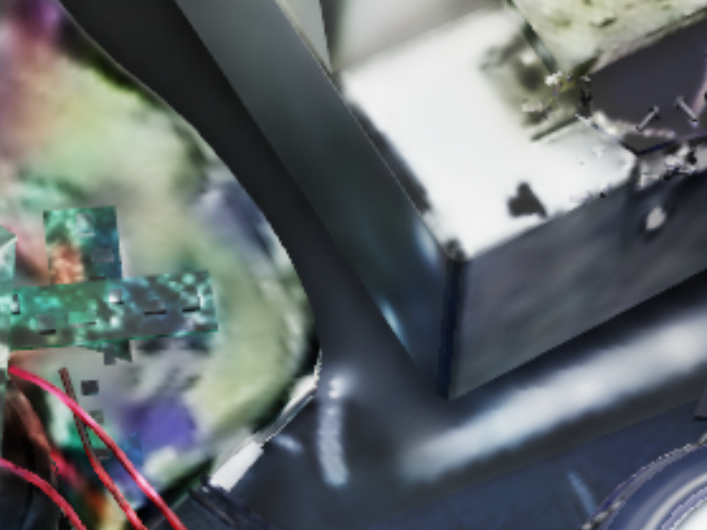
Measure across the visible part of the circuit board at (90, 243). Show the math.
Physical span: about 2.0 cm
Edge pixels: (45, 248), (118, 241)
Span in the image = sqrt((118 - 45)^2 + (248 - 241)^2) = 73 px
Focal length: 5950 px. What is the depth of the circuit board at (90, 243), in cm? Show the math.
Depth = focal length * physical span / span in the image = 5950 * 2.0 / 73 = 163.0 cm
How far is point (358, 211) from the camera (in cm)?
159.7
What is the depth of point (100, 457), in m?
1.598
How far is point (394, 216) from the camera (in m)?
1.571
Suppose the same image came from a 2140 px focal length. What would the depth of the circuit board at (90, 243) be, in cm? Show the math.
Depth = focal length * physical span / span in the image = 2140 * 2.0 / 73 = 58.6 cm
